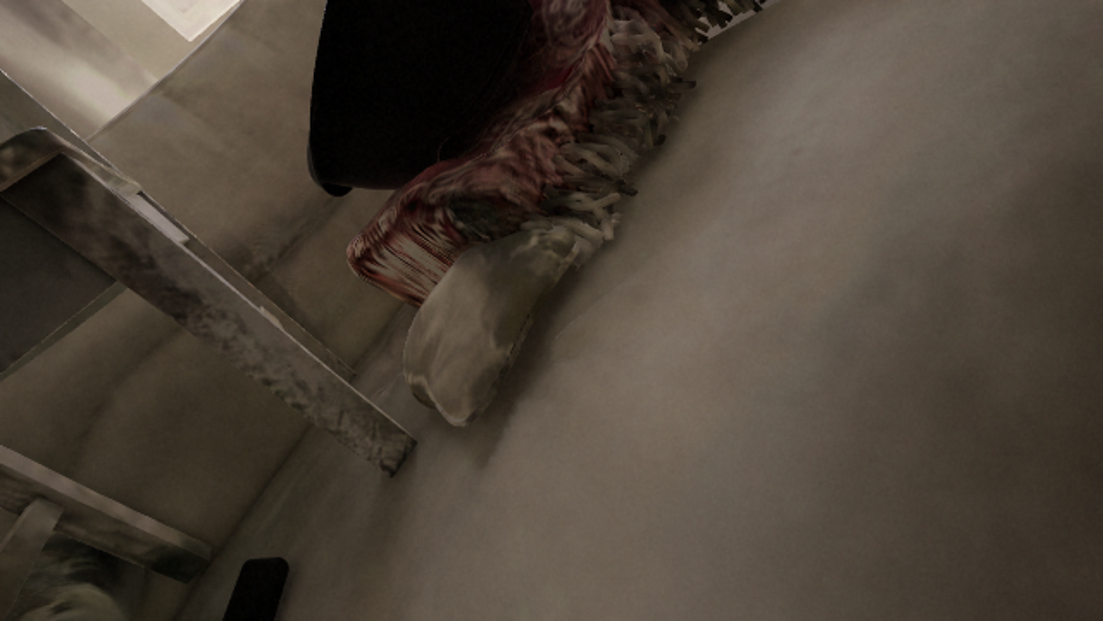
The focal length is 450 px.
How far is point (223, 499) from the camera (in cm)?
51.7
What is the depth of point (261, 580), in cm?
32.0
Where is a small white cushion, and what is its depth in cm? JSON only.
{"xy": [454, 368], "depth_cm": 25.3}
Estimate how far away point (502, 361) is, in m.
0.248
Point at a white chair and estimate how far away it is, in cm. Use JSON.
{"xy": [52, 244], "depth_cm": 20.7}
